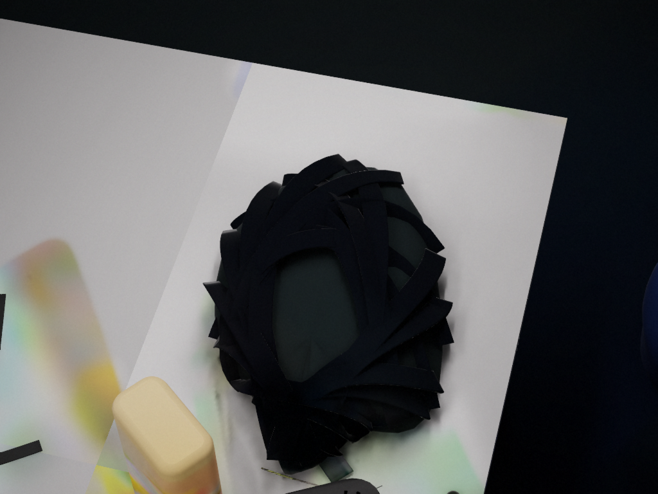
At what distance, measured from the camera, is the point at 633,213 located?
3539 millimetres

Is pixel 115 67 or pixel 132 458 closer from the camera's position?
pixel 132 458

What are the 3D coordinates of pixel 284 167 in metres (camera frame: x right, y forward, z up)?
(-0.076, 2.689, 0.138)

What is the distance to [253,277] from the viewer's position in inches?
94.35

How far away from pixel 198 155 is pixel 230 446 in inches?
22.99

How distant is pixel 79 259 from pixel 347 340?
0.513 m

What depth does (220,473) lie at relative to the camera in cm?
233.8

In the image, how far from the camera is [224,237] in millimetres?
2513

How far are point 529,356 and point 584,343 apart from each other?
0.408ft

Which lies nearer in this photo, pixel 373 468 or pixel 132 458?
pixel 132 458

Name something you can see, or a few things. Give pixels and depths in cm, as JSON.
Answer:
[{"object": "cream rounded block", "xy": [168, 441], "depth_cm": 202.6}]

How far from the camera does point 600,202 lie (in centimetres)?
356.1

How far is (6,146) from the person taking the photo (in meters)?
2.733

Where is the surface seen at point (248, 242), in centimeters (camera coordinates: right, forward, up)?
(-12.7, 245.8, 0.8)

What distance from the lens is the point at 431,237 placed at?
8.263 feet

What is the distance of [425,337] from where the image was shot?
2.409 meters

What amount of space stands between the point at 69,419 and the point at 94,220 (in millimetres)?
389

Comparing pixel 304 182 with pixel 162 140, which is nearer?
pixel 304 182
